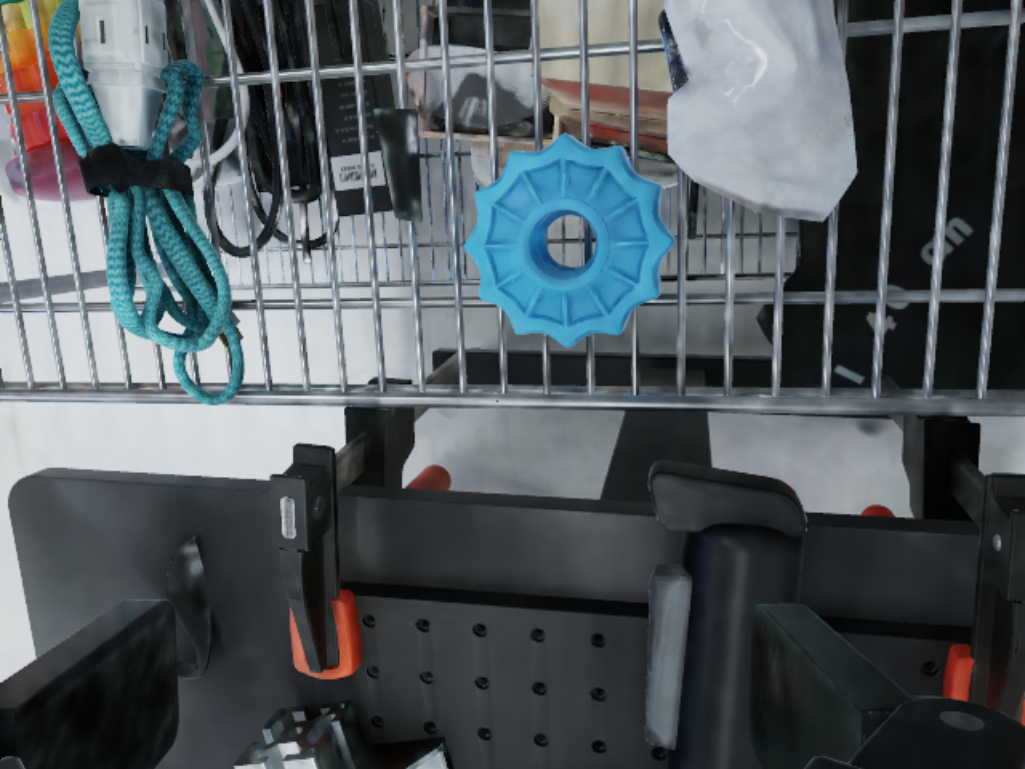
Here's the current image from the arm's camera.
What's the grasp width for the blue scalloped wheel at 545,186? Reply in plain English.
Answer: Close to 7.4 centimeters.
From where this photo was taken, how far away is the teal cable at 133,80? Reply in plain English.
Answer: Approximately 33.1 centimeters.
Tell me the distance between the camera and the blue scalloped wheel at 545,186. Reply in plain English.
Answer: Its depth is about 31.0 centimeters.
Do you think the black strip at 188,595 or the white plastic bag at 793,100 is closer to the camera? Reply in plain English.
Answer: The white plastic bag is in front.
